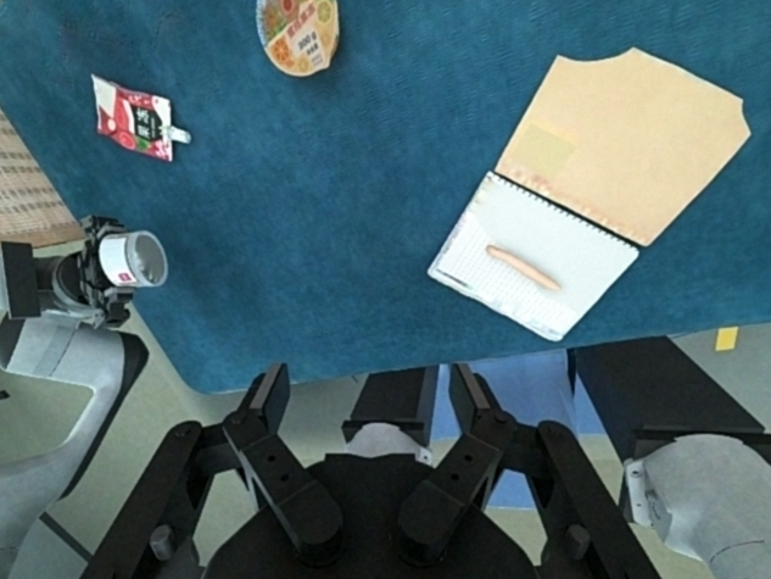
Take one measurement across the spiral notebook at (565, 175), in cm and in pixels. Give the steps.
Actual span ≈ 20.7 cm
Opposite edges: (509, 141), (660, 232)
Span in pixels = √((660 - 509)² + (232 - 141)²) = 176 px
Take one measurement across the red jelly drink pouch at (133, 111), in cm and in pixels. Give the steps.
Actual span ≈ 8.0 cm
Opposite edges: (122, 144), (140, 92)
Span in pixels = √((140 - 122)² + (144 - 92)²) = 55 px
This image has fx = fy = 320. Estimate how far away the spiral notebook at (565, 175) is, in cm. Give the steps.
Distance = focal length × actual span / span in pixels = 320 × 20.7 / 176 = 37.6 cm
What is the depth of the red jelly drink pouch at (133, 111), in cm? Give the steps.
Distance = focal length × actual span / span in pixels = 320 × 8.0 / 55 = 46.5 cm
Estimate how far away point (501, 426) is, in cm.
11.8
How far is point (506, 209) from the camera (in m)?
0.397
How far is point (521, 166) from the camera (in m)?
0.376
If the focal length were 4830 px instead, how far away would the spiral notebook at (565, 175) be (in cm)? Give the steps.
Distance = focal length × actual span / span in pixels = 4830 × 20.7 / 176 = 568.1 cm
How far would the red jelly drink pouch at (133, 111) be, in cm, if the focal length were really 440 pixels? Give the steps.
Distance = focal length × actual span / span in pixels = 440 × 8.0 / 55 = 64.0 cm
